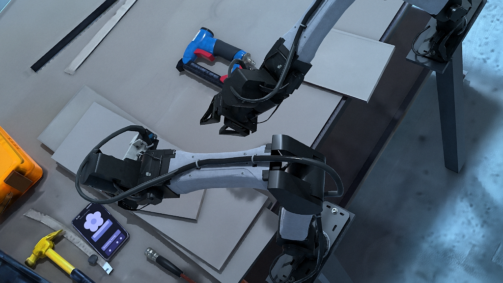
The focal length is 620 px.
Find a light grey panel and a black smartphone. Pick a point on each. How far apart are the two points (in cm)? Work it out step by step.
Light grey panel: pixel (222, 210), depth ~ 143.2 cm
Black smartphone: pixel (99, 232), depth ~ 154.5 cm
Offset in the image plane ~ 32.1 cm
Depth offset = 154.5 - 143.2 = 11.3 cm
Distance = sqrt(offset in the image plane**2 + depth offset**2) = sqrt(32.1**2 + 11.3**2) = 34.0 cm
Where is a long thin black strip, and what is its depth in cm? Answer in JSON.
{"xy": [92, 17], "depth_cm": 190.2}
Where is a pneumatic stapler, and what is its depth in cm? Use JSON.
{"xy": [191, 53], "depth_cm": 168.1}
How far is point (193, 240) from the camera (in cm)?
142.0
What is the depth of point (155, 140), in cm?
118.7
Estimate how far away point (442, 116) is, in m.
1.83
